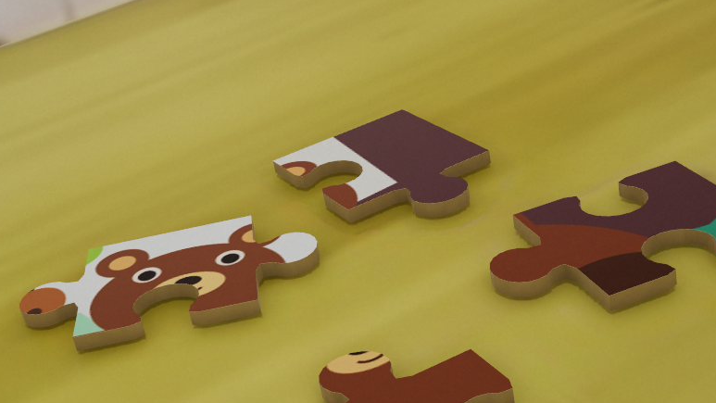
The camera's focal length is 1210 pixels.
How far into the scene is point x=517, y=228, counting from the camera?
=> 193 millimetres
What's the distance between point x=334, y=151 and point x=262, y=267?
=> 41 millimetres
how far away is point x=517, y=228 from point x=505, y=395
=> 45 millimetres
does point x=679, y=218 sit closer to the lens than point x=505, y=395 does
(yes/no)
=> No
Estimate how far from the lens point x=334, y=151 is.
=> 227 millimetres
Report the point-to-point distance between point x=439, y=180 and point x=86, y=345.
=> 66 millimetres
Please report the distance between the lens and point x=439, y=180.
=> 209 millimetres
